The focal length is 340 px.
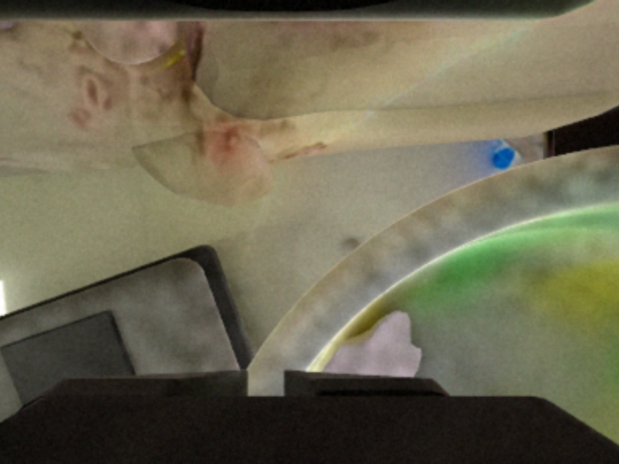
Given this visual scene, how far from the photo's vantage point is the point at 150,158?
1.020 feet

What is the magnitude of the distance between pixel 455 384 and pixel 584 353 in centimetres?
12.1

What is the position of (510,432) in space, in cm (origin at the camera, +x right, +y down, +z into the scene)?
(2.1, 2.1, 3.9)

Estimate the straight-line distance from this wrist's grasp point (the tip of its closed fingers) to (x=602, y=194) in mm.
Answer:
165

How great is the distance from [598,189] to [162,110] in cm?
28.3

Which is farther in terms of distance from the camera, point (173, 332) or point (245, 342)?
point (245, 342)

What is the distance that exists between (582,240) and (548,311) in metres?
0.101

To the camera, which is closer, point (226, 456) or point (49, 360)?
point (226, 456)

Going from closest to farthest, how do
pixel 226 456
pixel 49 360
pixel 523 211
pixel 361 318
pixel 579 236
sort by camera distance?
pixel 226 456, pixel 523 211, pixel 579 236, pixel 361 318, pixel 49 360

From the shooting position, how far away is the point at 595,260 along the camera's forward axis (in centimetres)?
30.6

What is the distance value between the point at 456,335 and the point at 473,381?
4.8cm

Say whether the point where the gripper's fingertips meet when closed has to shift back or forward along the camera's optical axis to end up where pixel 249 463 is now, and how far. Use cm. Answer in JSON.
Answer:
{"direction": "back", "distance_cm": 8.2}

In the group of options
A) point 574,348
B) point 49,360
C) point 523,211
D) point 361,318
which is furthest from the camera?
point 49,360

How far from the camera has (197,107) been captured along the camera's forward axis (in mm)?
268

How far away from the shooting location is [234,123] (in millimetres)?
278

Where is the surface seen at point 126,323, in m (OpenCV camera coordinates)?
(-0.282, 0.139, 0.501)

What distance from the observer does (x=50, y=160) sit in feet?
1.208

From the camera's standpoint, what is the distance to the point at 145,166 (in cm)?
32.2

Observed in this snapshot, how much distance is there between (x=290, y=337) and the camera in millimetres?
170

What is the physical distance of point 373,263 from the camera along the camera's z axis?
6.56 inches

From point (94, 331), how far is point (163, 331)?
0.351 ft

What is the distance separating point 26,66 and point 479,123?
1.275ft

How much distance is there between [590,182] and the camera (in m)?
0.160

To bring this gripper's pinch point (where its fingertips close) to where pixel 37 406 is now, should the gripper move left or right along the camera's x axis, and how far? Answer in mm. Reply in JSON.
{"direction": "left", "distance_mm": 17}

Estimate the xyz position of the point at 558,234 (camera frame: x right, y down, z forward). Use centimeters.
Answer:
(17.6, 0.2, 26.2)

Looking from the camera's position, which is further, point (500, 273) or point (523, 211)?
point (500, 273)

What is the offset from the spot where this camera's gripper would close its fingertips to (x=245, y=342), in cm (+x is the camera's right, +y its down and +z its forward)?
(-10.4, 14.7, 49.9)
